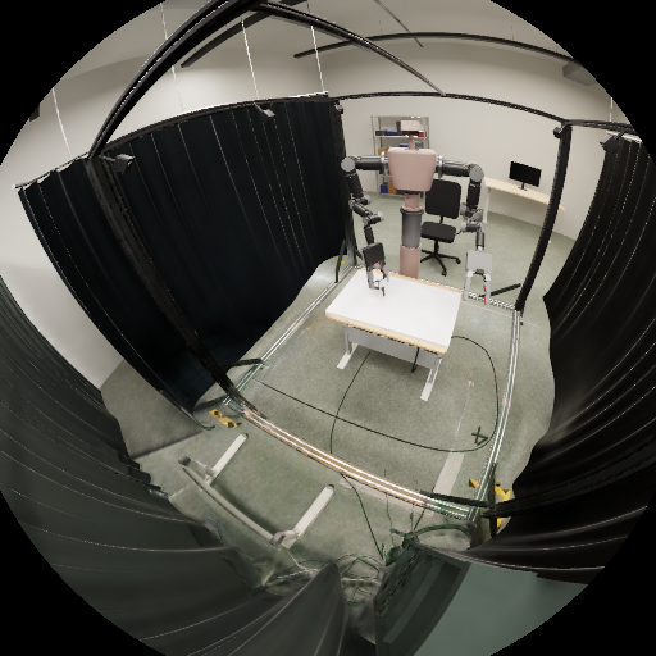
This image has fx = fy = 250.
Q: Camera distance of the chair near (443, 190) in m? Just the number.
A: 2.45
Q: Need depth of the point at (247, 255) from the camera. I need it in m. Just the number.
A: 2.04
Q: Which is farther from the spot the photo was taken from, the point at (310, 288) or the point at (295, 363)?
A: point at (310, 288)
Q: Distance from the point at (283, 369) to the chair near (443, 190) in m? Just the number.
A: 2.66
